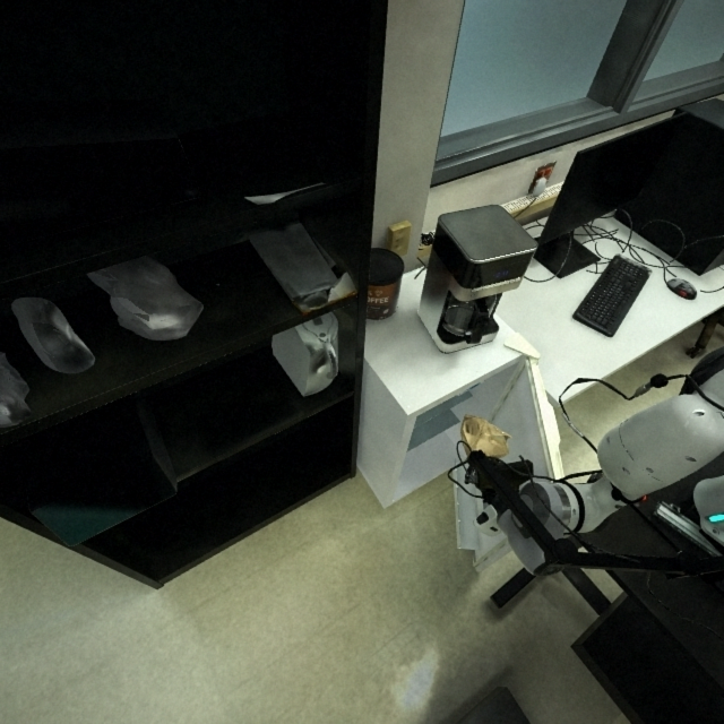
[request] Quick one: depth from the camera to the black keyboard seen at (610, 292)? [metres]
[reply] About 1.6 m.
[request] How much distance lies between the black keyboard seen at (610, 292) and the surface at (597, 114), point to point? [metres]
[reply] About 0.7 m.
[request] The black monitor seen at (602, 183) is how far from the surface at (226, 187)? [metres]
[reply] About 1.4 m.
